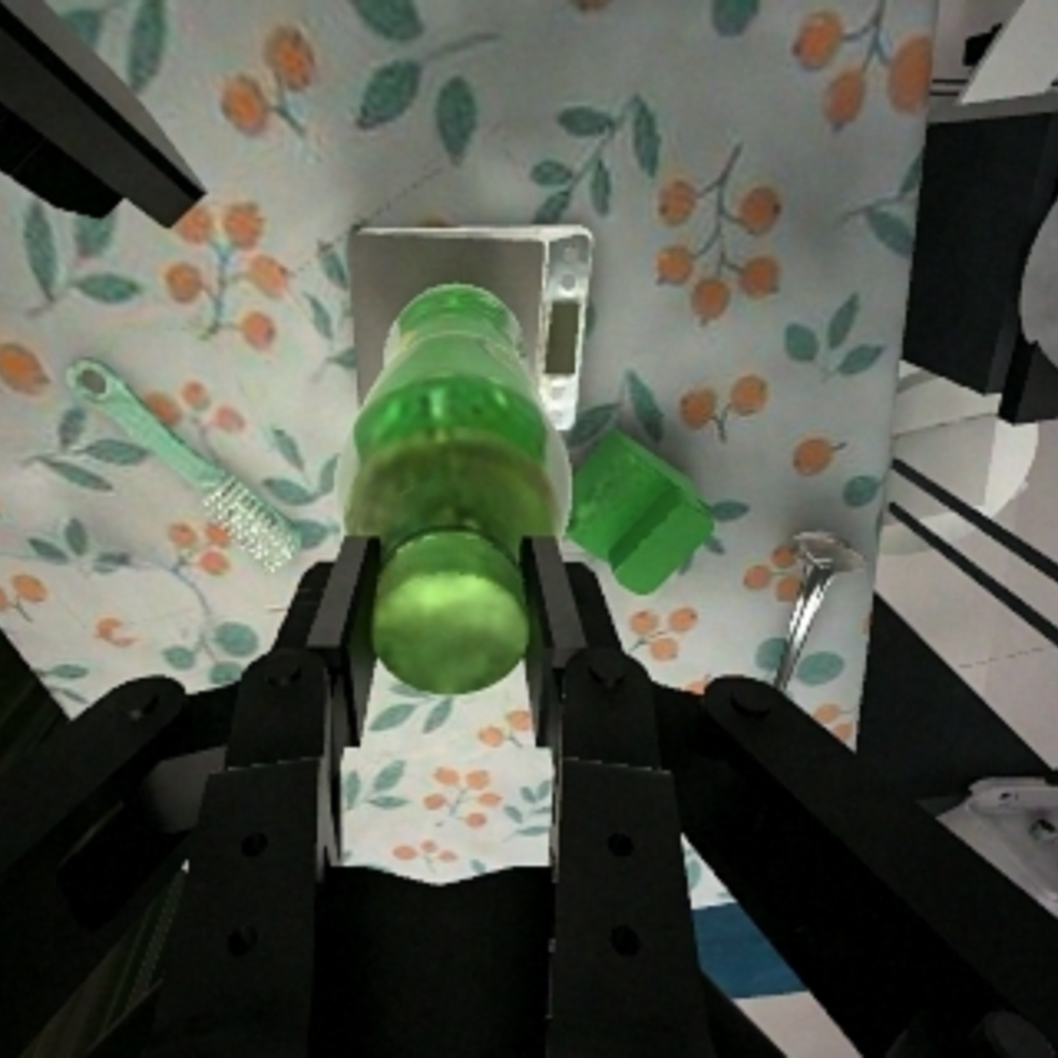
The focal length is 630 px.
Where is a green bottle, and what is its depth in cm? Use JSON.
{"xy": [481, 431], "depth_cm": 14.1}
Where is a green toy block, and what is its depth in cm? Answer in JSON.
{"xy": [643, 537], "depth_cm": 34.7}
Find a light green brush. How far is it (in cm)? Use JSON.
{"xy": [266, 520], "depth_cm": 39.6}
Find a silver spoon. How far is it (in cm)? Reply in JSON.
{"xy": [834, 550], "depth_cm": 39.7}
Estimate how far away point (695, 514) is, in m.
0.337
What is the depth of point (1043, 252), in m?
0.316
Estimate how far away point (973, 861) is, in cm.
6.6
